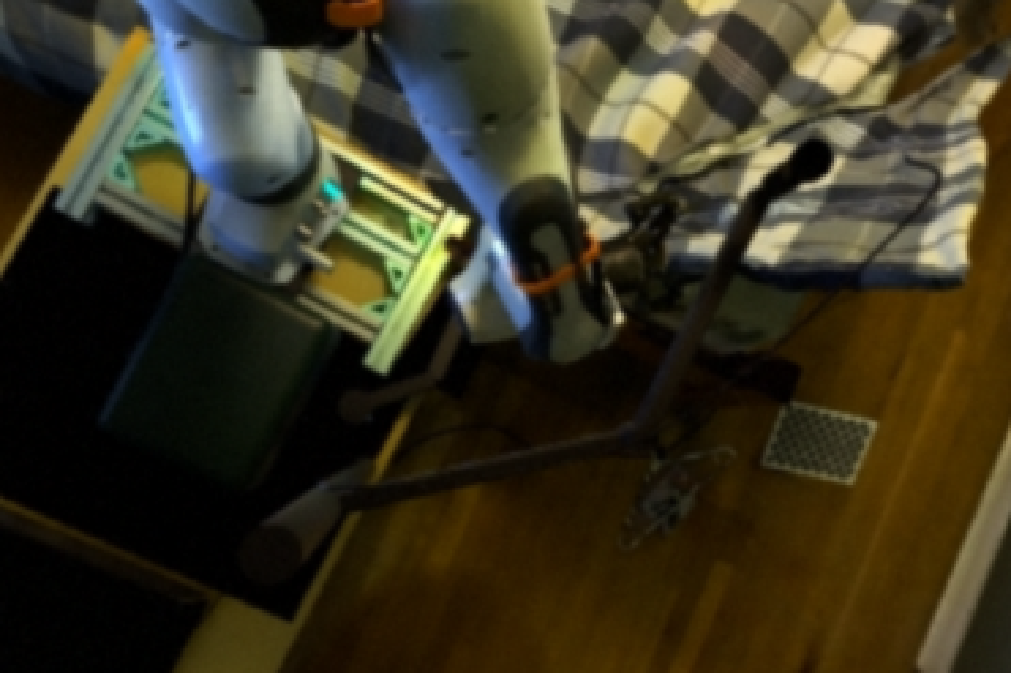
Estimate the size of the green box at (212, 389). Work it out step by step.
Physical size ≈ 26.2 cm
Endpoints: (173, 463), (267, 286)
Size in the image = sqrt((267 - 173)^2 + (463 - 286)^2) = 200 px
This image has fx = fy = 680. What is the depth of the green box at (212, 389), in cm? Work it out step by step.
Depth = focal length * physical size / size in the image = 680 * 26.2 / 200 = 89.1 cm
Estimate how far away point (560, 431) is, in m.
1.847
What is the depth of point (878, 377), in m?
2.021
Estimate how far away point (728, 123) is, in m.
1.221
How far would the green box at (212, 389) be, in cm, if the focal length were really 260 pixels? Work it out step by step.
Depth = focal length * physical size / size in the image = 260 * 26.2 / 200 = 34.1 cm
